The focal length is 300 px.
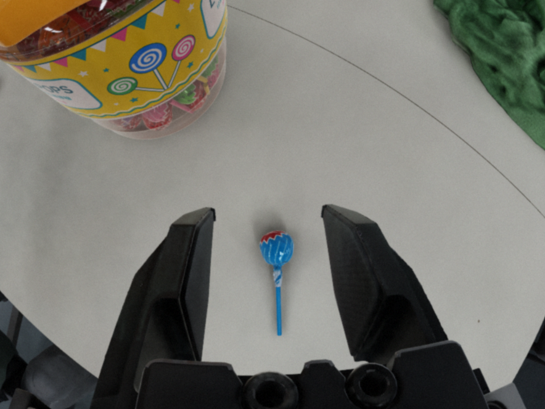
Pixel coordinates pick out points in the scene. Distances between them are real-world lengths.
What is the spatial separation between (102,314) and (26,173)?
0.170m

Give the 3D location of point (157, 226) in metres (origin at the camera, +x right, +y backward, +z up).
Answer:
(-0.099, -0.243, -0.019)

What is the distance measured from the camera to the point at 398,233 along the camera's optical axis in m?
0.255

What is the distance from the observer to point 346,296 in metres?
0.078

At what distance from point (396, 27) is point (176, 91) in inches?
10.29

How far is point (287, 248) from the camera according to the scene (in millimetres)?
224

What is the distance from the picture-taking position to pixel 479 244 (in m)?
0.259

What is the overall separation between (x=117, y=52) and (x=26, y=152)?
233mm

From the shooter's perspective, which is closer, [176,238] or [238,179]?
[176,238]

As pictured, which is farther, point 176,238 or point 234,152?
point 234,152

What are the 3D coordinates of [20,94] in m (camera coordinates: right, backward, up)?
(-0.294, -0.246, 0.131)

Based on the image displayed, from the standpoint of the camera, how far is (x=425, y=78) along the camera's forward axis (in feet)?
0.894

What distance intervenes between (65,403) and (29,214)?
295mm

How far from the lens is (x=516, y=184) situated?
0.269 meters

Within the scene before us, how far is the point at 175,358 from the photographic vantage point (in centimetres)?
6.1

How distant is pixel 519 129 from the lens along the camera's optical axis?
0.277m

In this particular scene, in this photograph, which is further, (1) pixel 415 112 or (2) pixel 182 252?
(1) pixel 415 112
